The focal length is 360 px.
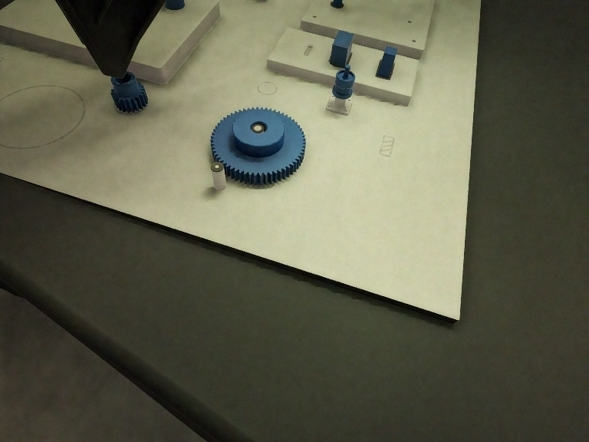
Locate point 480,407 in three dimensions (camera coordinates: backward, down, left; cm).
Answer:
(-17.6, 9.1, -9.1)

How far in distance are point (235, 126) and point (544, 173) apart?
0.732ft

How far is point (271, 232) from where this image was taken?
0.696 ft

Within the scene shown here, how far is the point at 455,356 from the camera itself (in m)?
0.189

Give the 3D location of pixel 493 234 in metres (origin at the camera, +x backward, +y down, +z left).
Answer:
(-0.231, 0.009, -0.127)

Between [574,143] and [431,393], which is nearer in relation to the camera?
[431,393]

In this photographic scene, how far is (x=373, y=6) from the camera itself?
0.340m

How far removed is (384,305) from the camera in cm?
20.1

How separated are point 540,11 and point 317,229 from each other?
384 millimetres

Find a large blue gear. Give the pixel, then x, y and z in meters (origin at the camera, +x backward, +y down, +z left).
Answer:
(258, 156), at (-0.228, -0.041, 0.022)

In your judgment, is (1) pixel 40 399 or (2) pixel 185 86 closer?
(2) pixel 185 86

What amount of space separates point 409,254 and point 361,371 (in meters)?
0.072

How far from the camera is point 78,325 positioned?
181mm

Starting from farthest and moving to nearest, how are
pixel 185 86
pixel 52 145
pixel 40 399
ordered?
1. pixel 40 399
2. pixel 185 86
3. pixel 52 145

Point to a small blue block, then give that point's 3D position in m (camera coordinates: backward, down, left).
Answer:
(388,61), at (-0.276, -0.121, -0.072)

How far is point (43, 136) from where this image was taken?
0.785ft

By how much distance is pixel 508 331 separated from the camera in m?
0.198

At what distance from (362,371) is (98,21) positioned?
22.7cm

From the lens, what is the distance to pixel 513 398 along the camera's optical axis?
0.589ft
